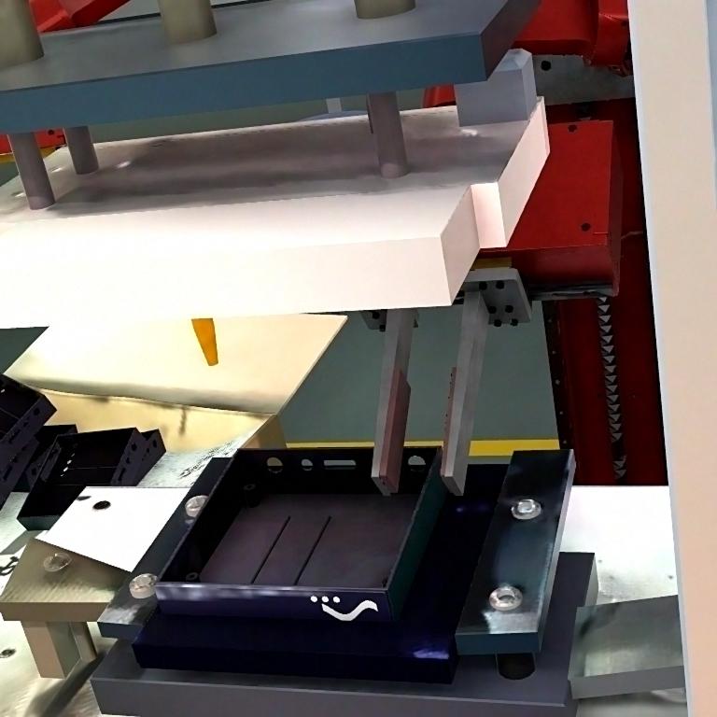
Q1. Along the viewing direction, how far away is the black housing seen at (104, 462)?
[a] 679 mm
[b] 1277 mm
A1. b

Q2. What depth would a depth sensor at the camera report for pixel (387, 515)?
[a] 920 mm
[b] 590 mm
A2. b

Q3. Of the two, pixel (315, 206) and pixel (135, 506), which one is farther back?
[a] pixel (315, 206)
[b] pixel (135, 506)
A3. b

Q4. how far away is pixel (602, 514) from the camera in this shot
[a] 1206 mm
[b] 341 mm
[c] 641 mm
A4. c

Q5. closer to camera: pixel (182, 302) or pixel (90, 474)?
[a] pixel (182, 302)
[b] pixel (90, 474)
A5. a

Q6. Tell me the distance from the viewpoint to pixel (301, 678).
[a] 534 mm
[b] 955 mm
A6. a

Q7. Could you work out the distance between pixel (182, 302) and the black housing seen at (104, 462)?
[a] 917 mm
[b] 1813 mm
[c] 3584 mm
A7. a

